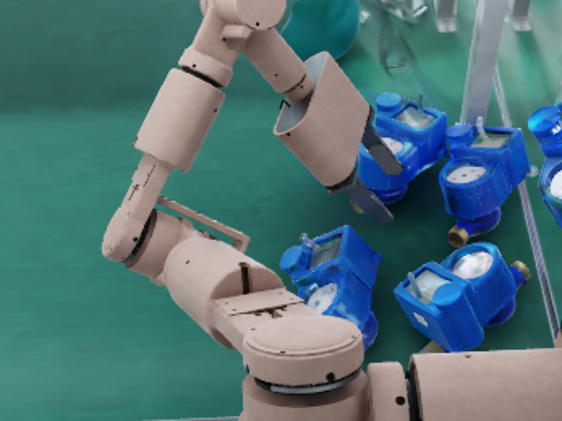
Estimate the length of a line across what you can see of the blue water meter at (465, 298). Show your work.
True span ≈ 18.5 cm
Opposite edges: (411, 323), (529, 269)
Span in pixels = √((529 − 411)² + (323 − 269)²) = 130 px
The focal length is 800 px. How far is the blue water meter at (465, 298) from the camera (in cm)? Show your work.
Distance from the camera = focal length × true span ÷ span in pixels = 800 × 18.5 ÷ 130 = 113.8 cm
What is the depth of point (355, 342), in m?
0.54
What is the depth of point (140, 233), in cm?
82.6
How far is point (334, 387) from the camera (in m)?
0.53
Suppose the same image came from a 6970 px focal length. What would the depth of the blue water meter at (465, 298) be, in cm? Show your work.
Distance from the camera = focal length × true span ÷ span in pixels = 6970 × 18.5 ÷ 130 = 991.9 cm
